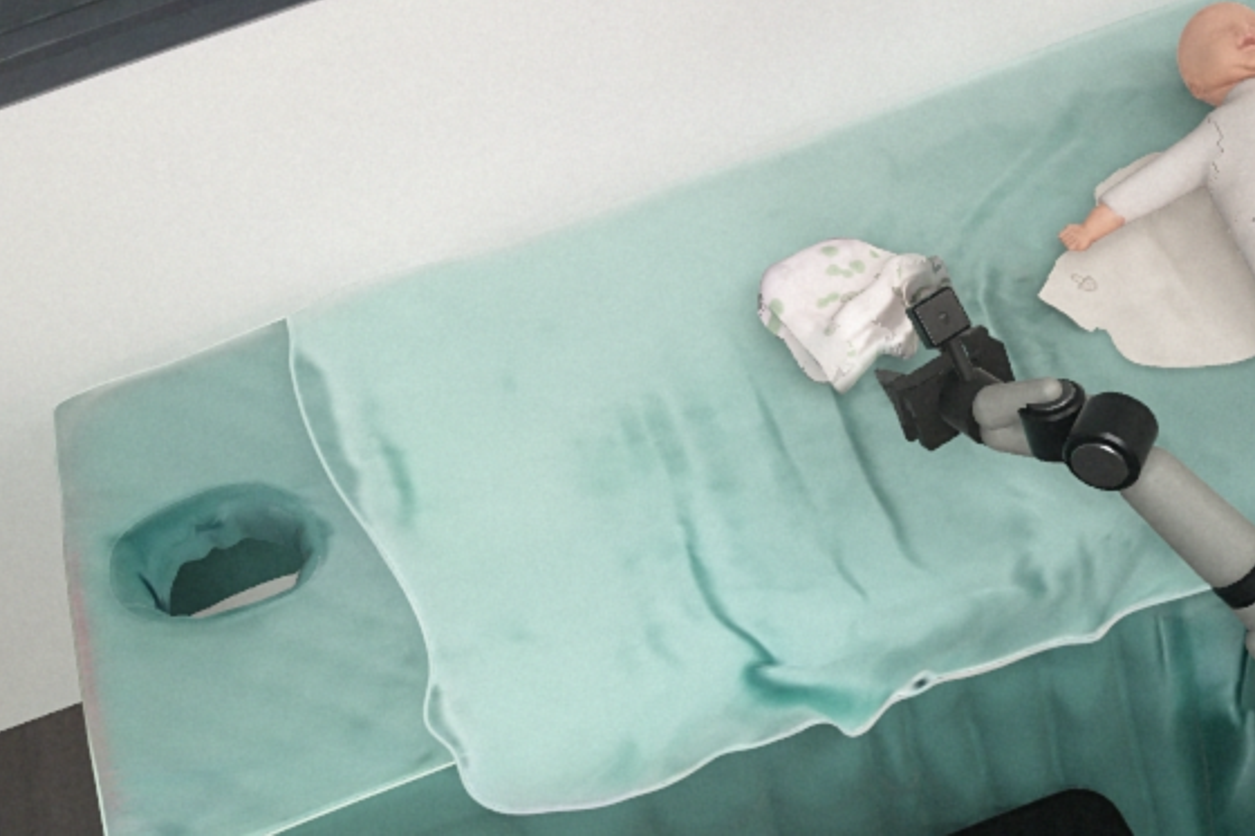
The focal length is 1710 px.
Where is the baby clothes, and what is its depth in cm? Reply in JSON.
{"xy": [848, 330], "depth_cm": 167.3}
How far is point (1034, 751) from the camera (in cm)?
170.8
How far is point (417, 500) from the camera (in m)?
1.708
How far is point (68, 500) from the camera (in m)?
1.794
